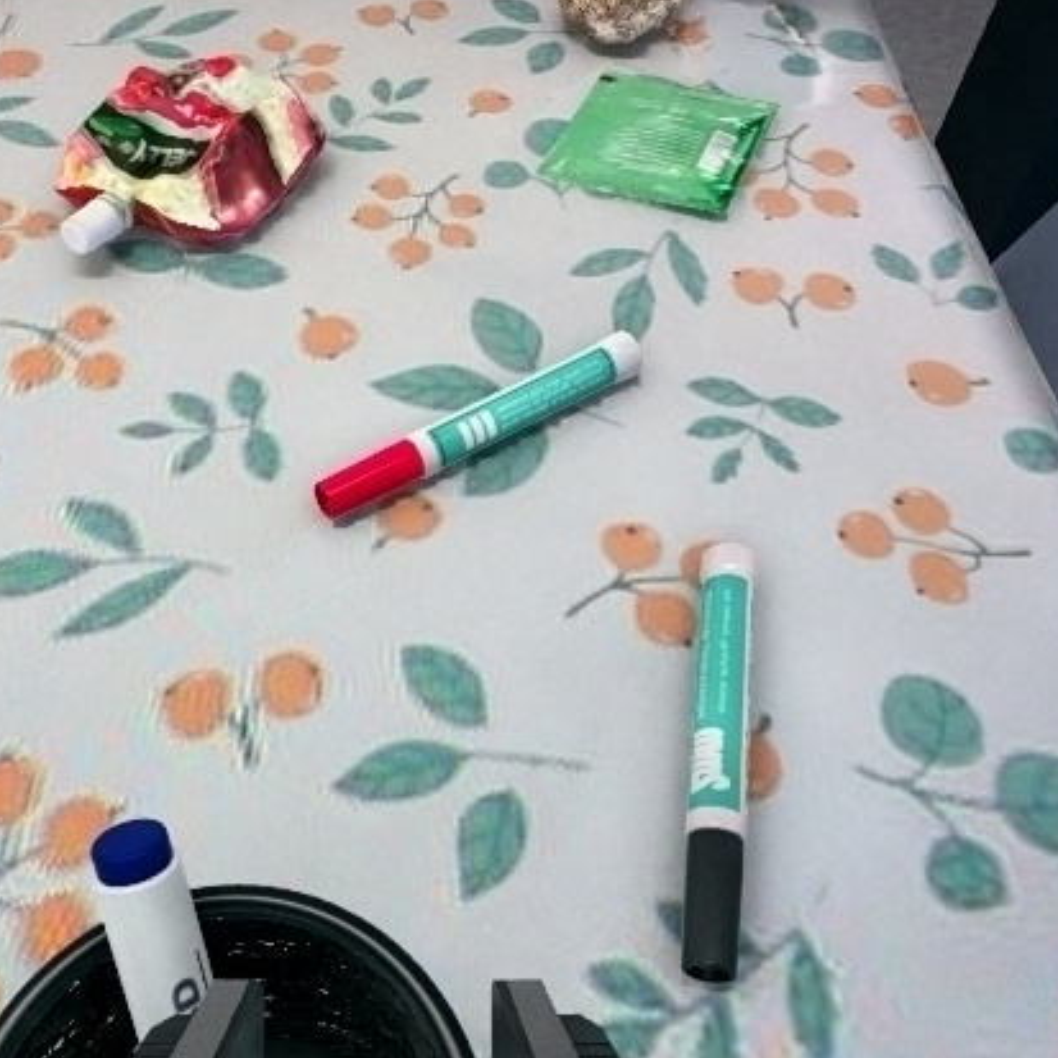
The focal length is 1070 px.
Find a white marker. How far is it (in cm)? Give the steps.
Position in the image: (149, 936)
Edge pixels: (107, 938), (196, 912)
Apparent span = √((196 - 107)² + (938 - 912)²) = 93 px
True span ≈ 1.5 cm
Distance from the camera = focal length × true span / apparent span = 1070 × 1.5 / 93 = 17.3 cm
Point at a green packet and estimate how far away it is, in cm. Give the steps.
Position in the image: (626, 144)
Edge pixels: (569, 123), (750, 159)
Apparent span = √((750 - 569)² + (159 - 123)²) = 185 px
True span ≈ 8.8 cm
Distance from the camera = focal length × true span / apparent span = 1070 × 8.8 / 185 = 50.9 cm
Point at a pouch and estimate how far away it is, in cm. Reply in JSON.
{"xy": [234, 167], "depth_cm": 45.4}
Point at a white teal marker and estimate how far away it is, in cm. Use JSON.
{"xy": [726, 562], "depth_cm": 34.3}
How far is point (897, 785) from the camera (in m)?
0.315
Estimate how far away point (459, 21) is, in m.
0.585
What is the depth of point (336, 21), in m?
0.585
